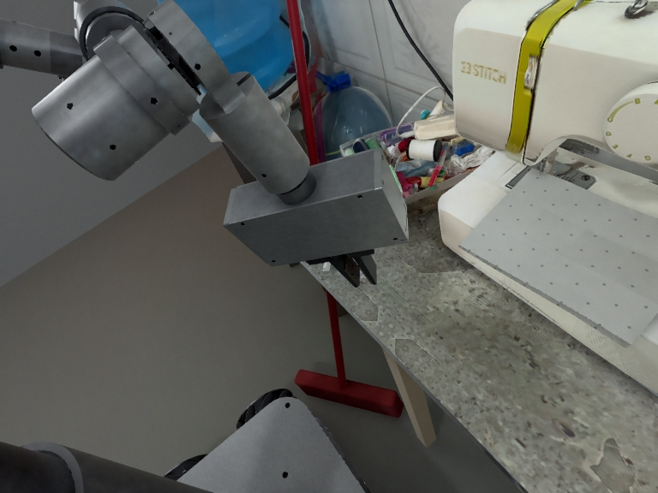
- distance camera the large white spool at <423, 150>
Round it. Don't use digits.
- fifty-three centimetres
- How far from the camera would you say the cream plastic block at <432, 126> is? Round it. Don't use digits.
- fifty-four centimetres
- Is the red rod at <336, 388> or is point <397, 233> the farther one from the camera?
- the red rod at <336, 388>
